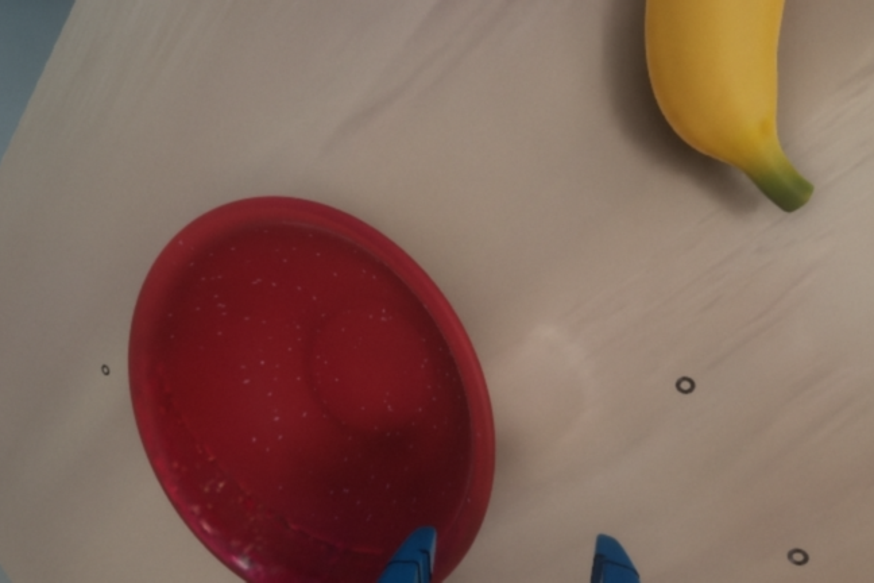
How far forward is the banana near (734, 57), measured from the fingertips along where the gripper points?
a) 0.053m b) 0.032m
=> a
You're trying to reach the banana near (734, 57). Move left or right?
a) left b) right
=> b
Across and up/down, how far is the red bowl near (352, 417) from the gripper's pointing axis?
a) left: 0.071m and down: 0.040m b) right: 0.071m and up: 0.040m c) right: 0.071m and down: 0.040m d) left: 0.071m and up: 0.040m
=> a
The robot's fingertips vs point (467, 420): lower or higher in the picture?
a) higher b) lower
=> b
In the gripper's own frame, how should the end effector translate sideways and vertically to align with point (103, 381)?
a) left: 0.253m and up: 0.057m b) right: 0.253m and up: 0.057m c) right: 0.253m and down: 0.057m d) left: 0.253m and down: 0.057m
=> d
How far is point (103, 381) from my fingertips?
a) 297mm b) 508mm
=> a
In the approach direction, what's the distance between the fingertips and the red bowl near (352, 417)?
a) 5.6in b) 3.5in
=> b
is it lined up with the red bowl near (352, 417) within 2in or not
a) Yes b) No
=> b
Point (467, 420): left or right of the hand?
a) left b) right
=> a
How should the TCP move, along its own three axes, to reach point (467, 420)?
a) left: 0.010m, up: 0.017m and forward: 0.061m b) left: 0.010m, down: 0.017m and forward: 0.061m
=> b
